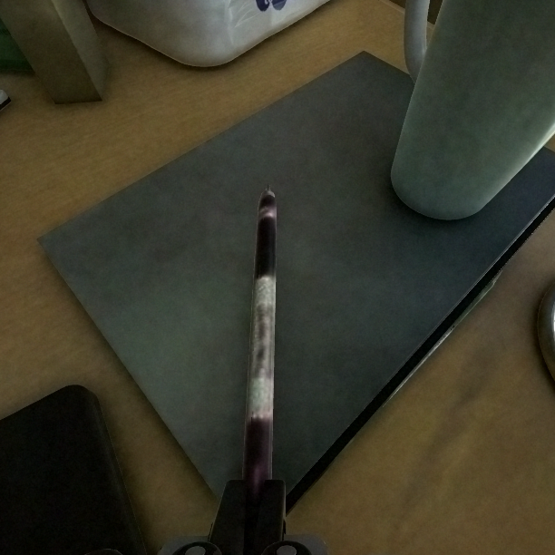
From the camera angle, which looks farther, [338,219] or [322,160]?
[322,160]

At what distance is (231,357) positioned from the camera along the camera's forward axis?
18.9cm

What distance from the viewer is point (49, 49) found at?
0.29 m

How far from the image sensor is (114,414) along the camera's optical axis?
19.5cm

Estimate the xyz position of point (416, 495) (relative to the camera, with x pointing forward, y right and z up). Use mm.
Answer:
(174, 73, -115)

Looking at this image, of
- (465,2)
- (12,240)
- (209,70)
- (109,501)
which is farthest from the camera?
(209,70)

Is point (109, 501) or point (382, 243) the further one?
point (382, 243)

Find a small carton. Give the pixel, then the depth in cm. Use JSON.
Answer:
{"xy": [37, 22], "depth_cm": 27.0}

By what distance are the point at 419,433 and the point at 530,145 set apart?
0.546 ft

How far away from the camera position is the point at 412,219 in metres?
0.23

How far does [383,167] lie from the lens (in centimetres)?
25.9

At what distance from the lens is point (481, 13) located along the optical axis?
13.5 cm

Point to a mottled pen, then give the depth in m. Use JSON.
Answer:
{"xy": [252, 473], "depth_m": 0.115}

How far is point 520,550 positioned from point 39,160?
1.397ft

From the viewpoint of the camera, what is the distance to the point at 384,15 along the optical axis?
1.347ft

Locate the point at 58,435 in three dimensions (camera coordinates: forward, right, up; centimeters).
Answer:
(17.7, -11.5, -8.3)

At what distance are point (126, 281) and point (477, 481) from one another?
0.23 metres

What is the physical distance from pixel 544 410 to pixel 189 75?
416mm

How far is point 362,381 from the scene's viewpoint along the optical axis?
0.596 feet
